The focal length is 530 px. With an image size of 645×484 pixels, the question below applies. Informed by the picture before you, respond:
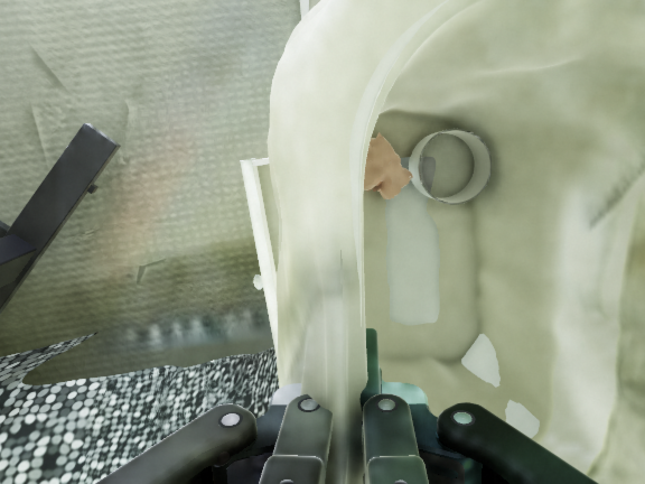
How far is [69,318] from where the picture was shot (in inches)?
50.33

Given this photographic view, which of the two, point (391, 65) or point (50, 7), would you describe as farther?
point (50, 7)

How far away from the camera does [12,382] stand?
786 mm

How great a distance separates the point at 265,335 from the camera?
1.314 metres

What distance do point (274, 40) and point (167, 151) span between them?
0.345m

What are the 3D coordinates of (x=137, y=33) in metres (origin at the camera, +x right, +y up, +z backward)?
(-0.396, 0.449, -1.176)

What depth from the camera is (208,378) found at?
0.740m

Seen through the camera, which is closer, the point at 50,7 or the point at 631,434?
the point at 631,434

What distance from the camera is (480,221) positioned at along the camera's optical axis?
404mm

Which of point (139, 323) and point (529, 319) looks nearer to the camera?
point (529, 319)

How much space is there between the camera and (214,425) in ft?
0.419

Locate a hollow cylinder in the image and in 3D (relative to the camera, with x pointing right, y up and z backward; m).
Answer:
(484, 168), at (0.120, 0.054, -0.384)

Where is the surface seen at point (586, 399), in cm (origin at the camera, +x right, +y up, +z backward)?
(14.0, -8.4, -27.3)

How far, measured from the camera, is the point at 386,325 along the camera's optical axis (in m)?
0.430

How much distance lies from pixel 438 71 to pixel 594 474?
21.4 centimetres

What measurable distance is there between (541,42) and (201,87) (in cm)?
112.6

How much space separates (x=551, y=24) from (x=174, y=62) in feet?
3.796

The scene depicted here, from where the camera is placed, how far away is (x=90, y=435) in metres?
0.702
